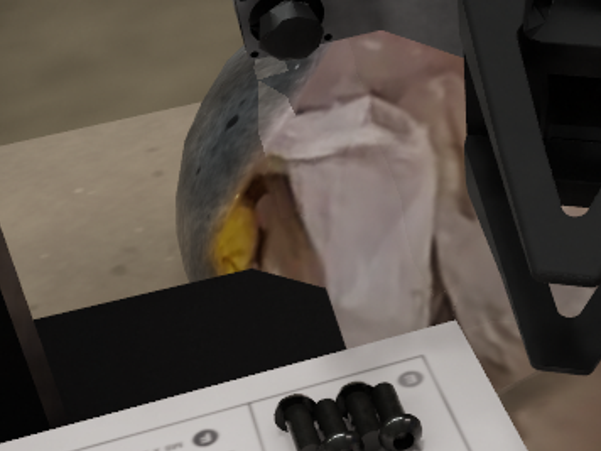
How far is point (137, 108) from where the picture was taken?
A: 1139 mm B: 2265 mm C: 4504 mm
B
How far does the short bolt at pixel (362, 404) lie from the point of view of this shot?
A: 236 mm B: 424 mm
B
Would point (581, 95) be farther from the viewpoint than point (113, 333)?
A: No B: Yes
A
Estimate depth: point (488, 159).
A: 175 mm B: 375 mm C: 1728 mm D: 805 mm
B
